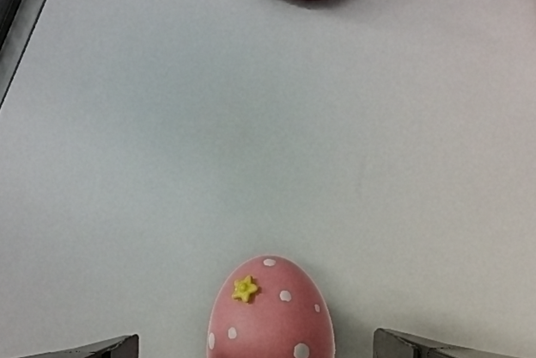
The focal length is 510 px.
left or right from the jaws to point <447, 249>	right
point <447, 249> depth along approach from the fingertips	5.8 cm
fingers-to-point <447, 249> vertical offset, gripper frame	1.1 cm up
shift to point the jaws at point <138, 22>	4.6 cm to the left; 9.9 cm up
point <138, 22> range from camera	21.4 cm
